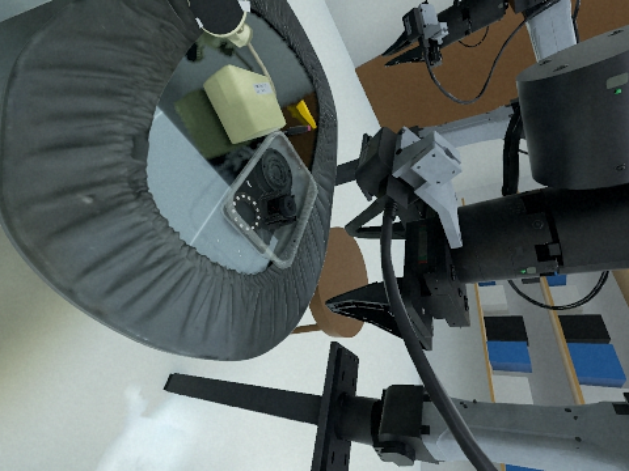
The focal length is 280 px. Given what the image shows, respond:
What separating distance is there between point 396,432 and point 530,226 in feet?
1.037

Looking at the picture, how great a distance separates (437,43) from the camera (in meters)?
0.518

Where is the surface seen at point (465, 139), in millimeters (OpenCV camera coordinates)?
(354, -228, 669)

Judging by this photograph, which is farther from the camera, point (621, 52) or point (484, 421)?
point (484, 421)

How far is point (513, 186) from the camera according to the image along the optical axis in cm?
19.0

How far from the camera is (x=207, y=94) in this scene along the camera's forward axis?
35.9 centimetres

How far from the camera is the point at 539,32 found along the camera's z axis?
48.7cm

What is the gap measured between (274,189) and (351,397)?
0.348 meters

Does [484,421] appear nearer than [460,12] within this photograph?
Yes

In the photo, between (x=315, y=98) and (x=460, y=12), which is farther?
(x=315, y=98)

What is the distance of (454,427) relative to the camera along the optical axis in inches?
3.71

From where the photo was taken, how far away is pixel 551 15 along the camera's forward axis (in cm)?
46.3

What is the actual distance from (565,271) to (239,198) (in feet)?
1.077

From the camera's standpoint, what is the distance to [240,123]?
0.359 m

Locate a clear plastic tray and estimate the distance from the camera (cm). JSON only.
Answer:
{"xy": [290, 234], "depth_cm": 42.5}

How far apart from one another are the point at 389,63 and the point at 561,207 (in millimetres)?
535

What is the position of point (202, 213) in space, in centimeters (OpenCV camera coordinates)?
(-13.4, -2.6, 32.9)

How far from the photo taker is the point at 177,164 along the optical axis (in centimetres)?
31.3
